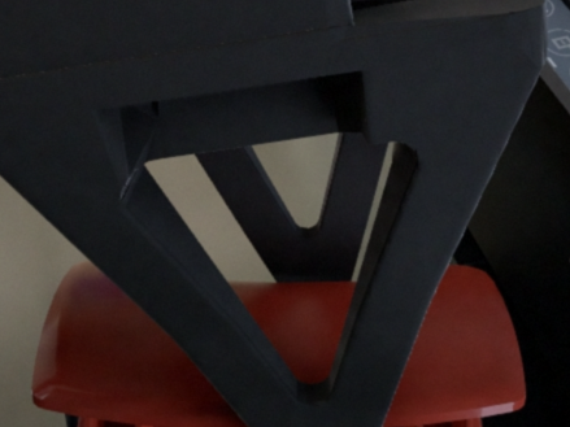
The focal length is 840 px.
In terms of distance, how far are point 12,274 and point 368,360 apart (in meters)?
0.341

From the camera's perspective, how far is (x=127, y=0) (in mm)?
89

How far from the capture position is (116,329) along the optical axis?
16.1cm

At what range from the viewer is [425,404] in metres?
0.140

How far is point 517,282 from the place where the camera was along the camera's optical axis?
338 mm

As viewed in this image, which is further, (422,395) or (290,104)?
(422,395)

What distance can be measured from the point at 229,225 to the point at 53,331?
0.292 meters

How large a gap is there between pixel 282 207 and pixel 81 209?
87 millimetres

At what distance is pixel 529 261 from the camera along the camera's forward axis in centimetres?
32.4

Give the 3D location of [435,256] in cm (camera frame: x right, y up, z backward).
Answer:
(2.0, -0.6, -11.2)

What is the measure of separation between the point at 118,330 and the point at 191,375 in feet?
0.071

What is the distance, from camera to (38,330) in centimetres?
40.9

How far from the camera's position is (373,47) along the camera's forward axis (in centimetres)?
9.0

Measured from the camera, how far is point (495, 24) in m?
0.089

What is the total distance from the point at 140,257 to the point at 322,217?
3.18 inches

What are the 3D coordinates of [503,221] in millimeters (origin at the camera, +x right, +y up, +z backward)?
(87, -3, -337)

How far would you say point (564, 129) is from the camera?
278mm

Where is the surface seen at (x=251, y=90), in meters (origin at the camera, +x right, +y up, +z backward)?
(-0.004, 0.015, -0.101)

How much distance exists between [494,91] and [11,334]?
0.357m
